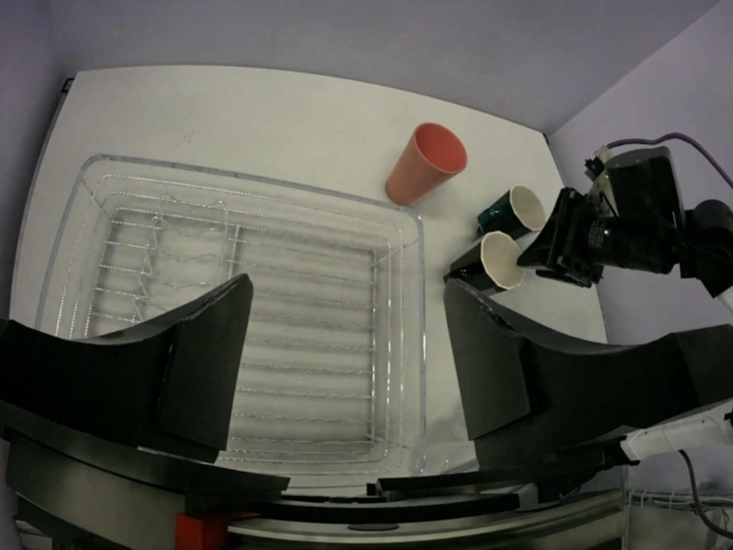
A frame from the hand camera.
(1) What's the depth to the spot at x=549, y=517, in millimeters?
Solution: around 27 millimeters
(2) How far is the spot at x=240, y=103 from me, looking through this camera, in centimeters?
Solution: around 50.1 centimeters
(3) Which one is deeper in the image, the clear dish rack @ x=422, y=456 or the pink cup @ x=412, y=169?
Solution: the pink cup
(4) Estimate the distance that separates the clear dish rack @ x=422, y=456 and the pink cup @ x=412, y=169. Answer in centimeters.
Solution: around 36.1 centimeters
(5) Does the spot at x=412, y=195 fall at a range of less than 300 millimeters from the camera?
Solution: no
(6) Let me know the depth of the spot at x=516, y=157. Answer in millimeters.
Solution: around 730 millimeters
